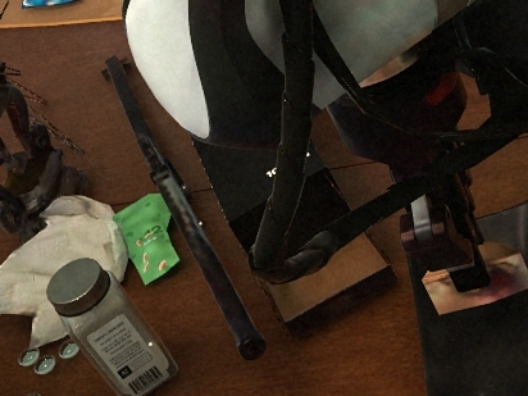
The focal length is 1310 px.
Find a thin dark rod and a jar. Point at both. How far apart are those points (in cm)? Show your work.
Thin dark rod: at (231, 306), depth: about 87.1 cm
Jar: at (117, 353), depth: about 89.5 cm
Offset in the image plane: about 8.6 cm
Depth offset = 89.5 - 87.1 = 2.4 cm
Distance = sqrt(offset in the image plane^2 + depth offset^2) = sqrt(8.6^2 + 2.4^2) = 8.9 cm
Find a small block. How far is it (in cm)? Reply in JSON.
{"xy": [503, 271], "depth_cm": 80.0}
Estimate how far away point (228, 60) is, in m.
0.501
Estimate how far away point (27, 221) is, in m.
1.089
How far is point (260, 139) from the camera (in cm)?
54.1
